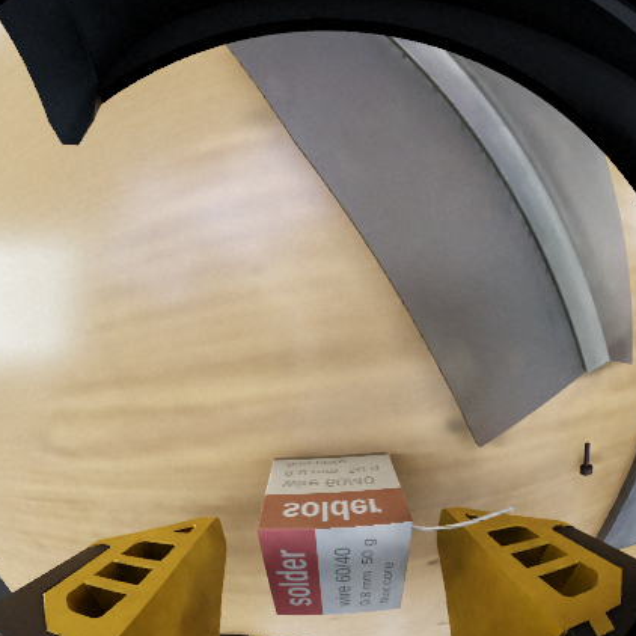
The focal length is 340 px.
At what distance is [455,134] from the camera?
83 millimetres

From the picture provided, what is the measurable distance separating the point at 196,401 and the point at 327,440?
41 mm

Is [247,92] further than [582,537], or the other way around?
[247,92]

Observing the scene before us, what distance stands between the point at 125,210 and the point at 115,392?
2.29 inches

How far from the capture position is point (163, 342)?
0.093 metres

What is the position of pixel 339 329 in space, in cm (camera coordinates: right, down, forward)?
(0.6, 0.3, 9.2)

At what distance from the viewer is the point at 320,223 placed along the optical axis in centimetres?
8.9

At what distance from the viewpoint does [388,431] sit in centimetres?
9.5

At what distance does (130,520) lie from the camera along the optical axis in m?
0.100

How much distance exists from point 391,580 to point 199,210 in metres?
0.111

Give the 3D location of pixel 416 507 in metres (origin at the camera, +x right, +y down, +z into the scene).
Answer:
(0.034, 0.063, 0.098)

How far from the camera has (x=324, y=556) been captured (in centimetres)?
6.2

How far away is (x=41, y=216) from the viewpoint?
88 mm

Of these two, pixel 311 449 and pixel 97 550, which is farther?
pixel 311 449

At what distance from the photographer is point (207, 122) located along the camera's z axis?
86mm

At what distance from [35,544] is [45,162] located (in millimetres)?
185

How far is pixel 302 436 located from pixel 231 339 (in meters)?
0.035

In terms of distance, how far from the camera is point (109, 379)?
94mm

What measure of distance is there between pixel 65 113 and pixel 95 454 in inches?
4.91

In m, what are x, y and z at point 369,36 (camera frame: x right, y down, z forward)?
(0.016, -0.089, 0.079)

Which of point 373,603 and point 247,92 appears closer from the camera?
point 373,603
